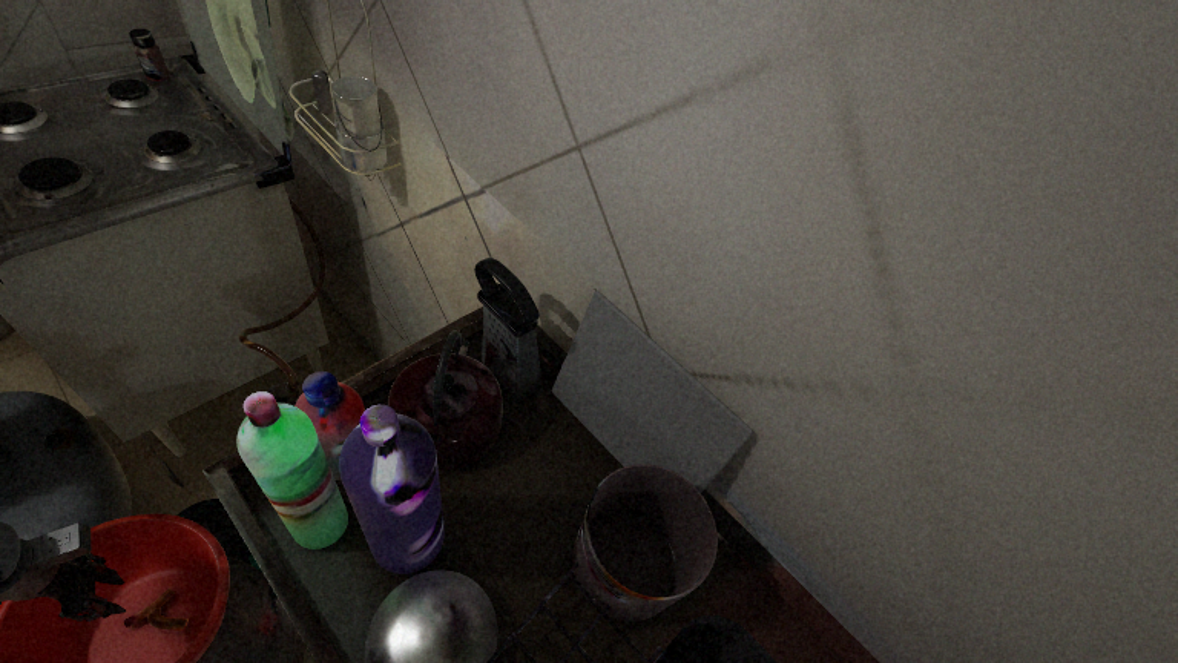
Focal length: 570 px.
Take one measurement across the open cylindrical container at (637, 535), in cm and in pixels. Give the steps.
True span ≈ 17.6 cm
Endpoints: (596, 489), (688, 592)
Span in pixels = √((688 - 596)² + (592 - 489)²) = 138 px
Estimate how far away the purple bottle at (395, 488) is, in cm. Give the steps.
True span ≈ 10.1 cm
Endpoints: (346, 494), (440, 484)
Span in pixels = √((440 - 346)² + (494 - 484)²) = 95 px
Depth = focal length · true span / span in pixels = 570 · 10.1 / 95 = 60.6 cm
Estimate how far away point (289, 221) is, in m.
1.368
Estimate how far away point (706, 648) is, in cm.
88.3
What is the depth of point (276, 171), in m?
1.246
